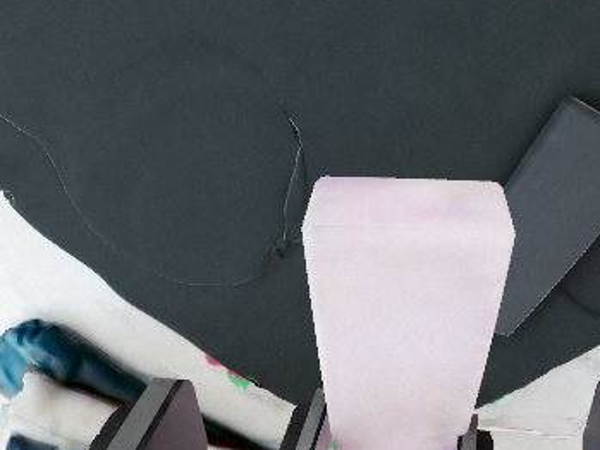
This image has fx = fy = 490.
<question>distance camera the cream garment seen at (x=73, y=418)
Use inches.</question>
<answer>16in</answer>
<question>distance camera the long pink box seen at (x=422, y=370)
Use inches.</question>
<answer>5in</answer>
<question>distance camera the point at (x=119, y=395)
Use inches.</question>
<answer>18in</answer>
